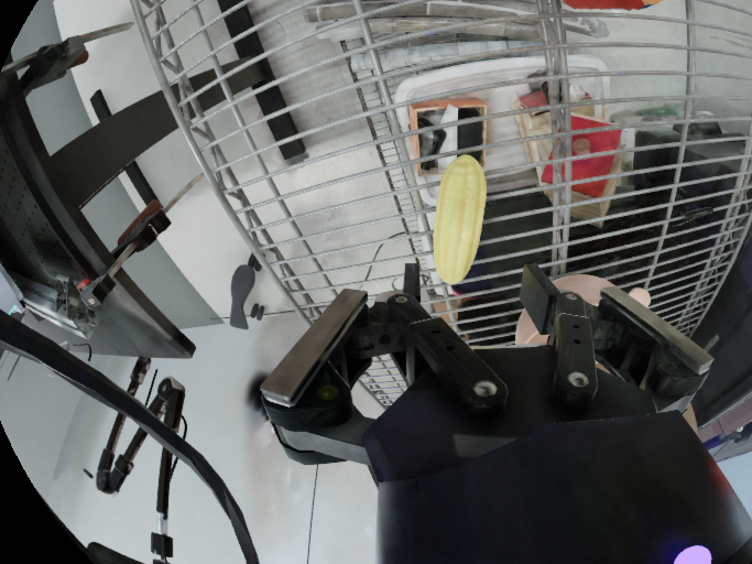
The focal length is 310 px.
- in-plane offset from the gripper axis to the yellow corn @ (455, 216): Left 5 millimetres, then up 25 millimetres.
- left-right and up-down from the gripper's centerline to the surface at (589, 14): Right 75 millimetres, then up 160 millimetres.
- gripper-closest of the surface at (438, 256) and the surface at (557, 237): The surface at (438, 256).
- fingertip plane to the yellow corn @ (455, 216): 36 millimetres.
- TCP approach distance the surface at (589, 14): 17 millimetres.
